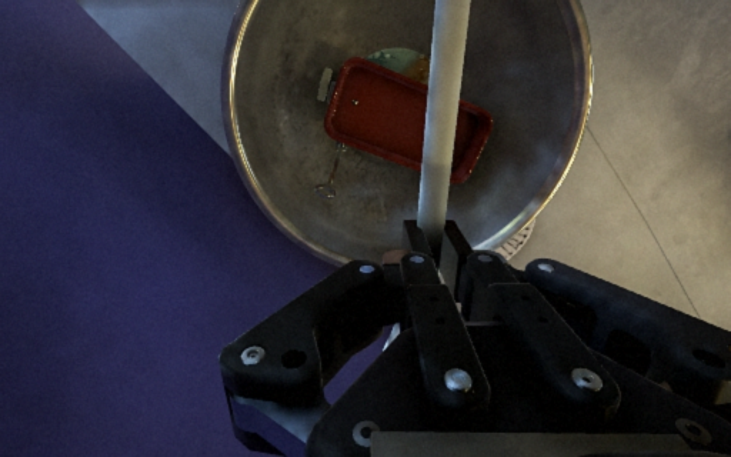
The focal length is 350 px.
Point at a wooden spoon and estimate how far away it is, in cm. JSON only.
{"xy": [444, 133], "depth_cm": 13.5}
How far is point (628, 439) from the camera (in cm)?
6.2
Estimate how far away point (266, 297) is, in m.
0.257
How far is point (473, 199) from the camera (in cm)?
25.1
